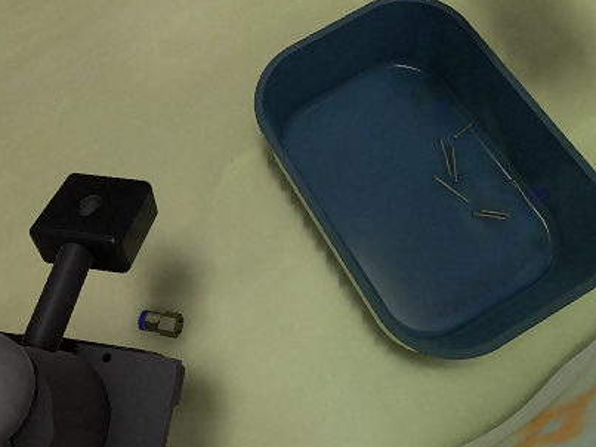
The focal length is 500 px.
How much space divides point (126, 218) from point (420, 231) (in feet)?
0.76

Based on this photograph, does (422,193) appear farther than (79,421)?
Yes

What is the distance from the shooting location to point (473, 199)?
1.263ft

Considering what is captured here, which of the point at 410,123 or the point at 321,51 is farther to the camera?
the point at 410,123

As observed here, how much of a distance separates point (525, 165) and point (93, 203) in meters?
0.30

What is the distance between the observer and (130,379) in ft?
0.69

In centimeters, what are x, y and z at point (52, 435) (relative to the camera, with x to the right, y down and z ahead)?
(-7.9, 6.8, 16.1)

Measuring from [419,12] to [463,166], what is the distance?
0.393ft

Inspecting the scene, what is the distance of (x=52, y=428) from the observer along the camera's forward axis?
0.531 ft

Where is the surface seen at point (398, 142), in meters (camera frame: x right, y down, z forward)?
(0.080, -0.064, 0.402)

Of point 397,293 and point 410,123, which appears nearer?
point 397,293

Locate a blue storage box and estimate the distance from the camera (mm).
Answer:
(336,141), 406 mm

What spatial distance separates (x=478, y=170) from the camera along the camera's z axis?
39.1 cm

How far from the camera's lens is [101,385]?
205 mm

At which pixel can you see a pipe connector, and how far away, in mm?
[173, 329], 357 mm

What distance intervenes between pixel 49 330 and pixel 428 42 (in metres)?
0.34

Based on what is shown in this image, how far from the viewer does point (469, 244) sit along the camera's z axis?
375 mm

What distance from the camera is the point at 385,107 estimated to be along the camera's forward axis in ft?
1.35

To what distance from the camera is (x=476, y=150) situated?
39.6 centimetres
